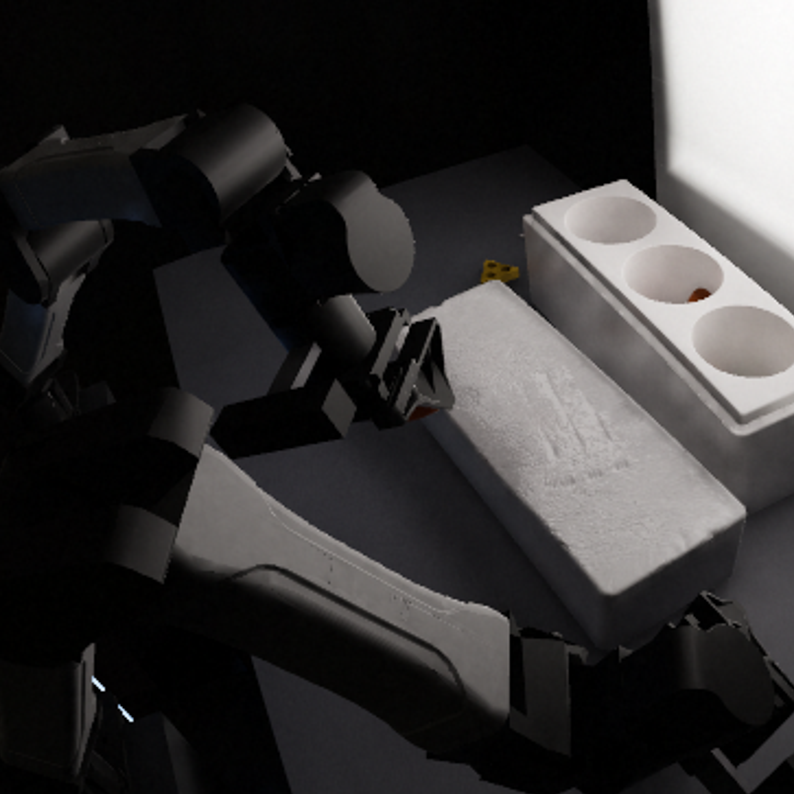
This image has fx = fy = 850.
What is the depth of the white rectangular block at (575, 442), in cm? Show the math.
Actual size ≈ 16.0 cm
Edges: (490, 509), (632, 399)
Apparent size = √((632 − 490)² + (509 − 399)²) = 180 px
Depth = focal length × actual size ÷ apparent size = 850 × 16.0 ÷ 180 = 75.6 cm
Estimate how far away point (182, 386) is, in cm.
100.2
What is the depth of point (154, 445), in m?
0.327
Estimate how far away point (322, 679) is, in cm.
37.0
